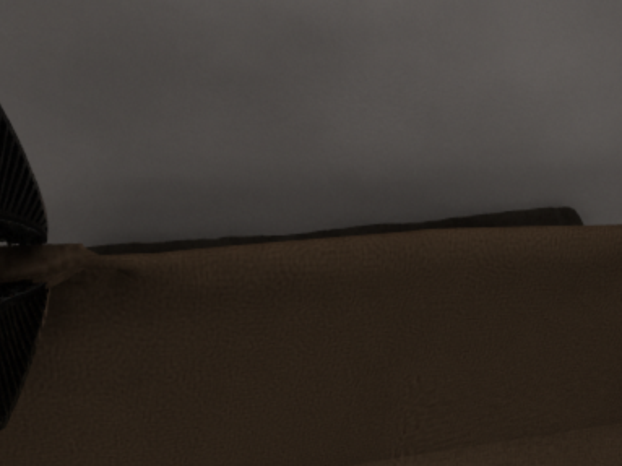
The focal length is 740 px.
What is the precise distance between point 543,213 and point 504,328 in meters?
0.143

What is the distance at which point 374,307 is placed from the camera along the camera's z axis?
24.6cm

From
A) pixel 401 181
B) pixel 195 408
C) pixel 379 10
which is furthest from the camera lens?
pixel 379 10

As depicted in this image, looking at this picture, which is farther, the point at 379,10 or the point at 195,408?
the point at 379,10

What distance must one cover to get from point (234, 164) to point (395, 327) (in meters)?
0.138

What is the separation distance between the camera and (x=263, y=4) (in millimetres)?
393

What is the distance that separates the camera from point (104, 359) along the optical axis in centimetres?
21.9

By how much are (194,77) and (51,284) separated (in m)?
0.197

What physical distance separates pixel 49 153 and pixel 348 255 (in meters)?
0.169

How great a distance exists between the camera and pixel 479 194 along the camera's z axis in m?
0.395

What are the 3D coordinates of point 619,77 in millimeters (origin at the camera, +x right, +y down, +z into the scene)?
(182, -91, 452)

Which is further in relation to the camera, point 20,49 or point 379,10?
point 379,10

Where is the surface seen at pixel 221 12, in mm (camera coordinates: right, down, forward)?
(-46, -112, 383)

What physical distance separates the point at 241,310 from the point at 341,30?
223mm

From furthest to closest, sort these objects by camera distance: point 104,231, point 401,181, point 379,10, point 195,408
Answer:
point 379,10 > point 401,181 > point 104,231 > point 195,408

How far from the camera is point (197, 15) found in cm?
37.8

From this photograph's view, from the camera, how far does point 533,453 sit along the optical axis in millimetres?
312

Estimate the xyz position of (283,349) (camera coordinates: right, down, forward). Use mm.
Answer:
(-9, 38, 240)

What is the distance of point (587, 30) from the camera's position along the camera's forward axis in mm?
456

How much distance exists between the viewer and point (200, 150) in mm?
355

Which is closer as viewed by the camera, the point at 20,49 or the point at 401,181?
the point at 20,49

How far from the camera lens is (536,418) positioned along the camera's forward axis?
1.004ft

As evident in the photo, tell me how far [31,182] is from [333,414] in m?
0.139
